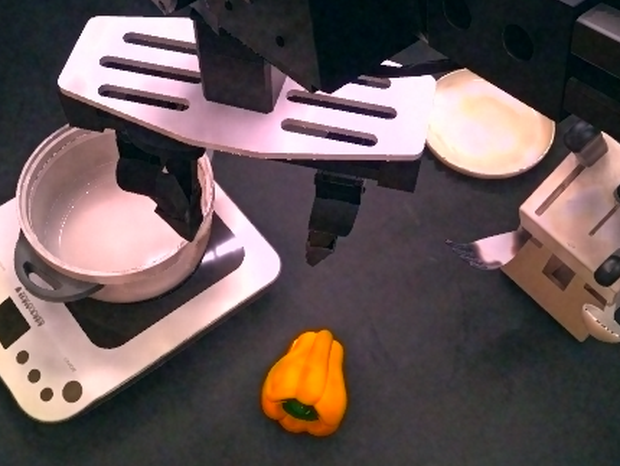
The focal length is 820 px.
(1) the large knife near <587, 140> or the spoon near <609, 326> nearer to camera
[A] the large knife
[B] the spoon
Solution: A
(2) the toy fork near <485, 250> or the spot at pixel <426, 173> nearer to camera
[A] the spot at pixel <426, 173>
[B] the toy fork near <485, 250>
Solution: B
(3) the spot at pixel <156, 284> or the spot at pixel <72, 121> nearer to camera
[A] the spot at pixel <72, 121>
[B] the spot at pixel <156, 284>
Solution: A
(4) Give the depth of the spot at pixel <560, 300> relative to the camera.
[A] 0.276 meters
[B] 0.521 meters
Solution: B
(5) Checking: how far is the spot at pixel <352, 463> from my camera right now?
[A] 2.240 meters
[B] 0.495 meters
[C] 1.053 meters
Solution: B
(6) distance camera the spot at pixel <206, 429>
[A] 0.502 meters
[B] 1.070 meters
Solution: A
